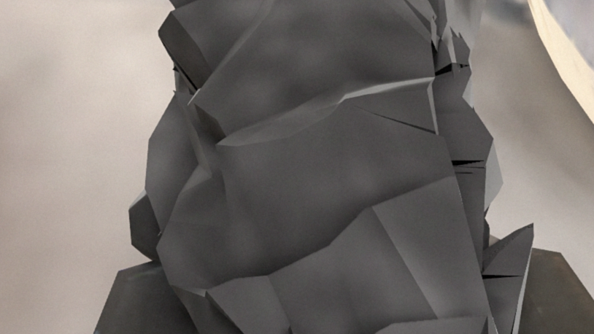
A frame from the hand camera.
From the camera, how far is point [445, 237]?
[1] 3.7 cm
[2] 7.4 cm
2
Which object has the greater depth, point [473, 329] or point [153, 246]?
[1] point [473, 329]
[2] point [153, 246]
2
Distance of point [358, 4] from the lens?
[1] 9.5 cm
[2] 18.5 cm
1
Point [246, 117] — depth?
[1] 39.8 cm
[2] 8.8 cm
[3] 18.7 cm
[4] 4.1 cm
2
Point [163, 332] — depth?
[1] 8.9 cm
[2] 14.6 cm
1
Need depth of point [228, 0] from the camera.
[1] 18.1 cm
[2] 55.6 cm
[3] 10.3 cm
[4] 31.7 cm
3
